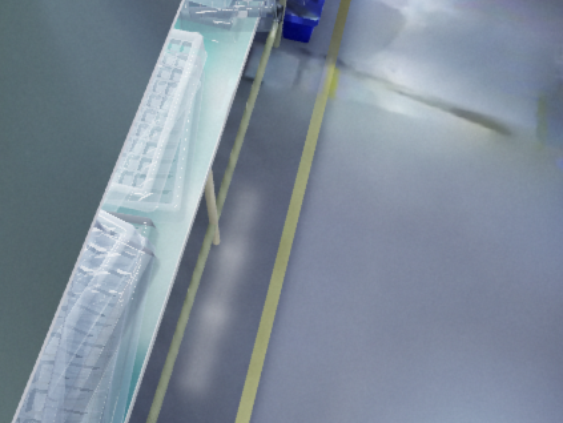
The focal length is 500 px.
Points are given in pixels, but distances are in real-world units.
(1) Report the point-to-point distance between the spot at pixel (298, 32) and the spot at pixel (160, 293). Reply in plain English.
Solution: Between the spot at pixel (298, 32) and the spot at pixel (160, 293), the distance is 145.3 centimeters.
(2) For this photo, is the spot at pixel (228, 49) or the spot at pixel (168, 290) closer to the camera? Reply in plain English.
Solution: The spot at pixel (228, 49) and the spot at pixel (168, 290) differ in depth, and the closer of them is the spot at pixel (168, 290).
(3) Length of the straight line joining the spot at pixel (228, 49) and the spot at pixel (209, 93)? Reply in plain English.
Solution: The spot at pixel (228, 49) and the spot at pixel (209, 93) are 11.7 centimeters apart.
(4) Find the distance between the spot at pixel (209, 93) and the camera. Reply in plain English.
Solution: The z-distance from the camera to the spot at pixel (209, 93) is 103.1 centimeters.
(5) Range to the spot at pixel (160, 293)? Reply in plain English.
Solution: The estimated depth of the spot at pixel (160, 293) from the camera is 85.9 centimeters.
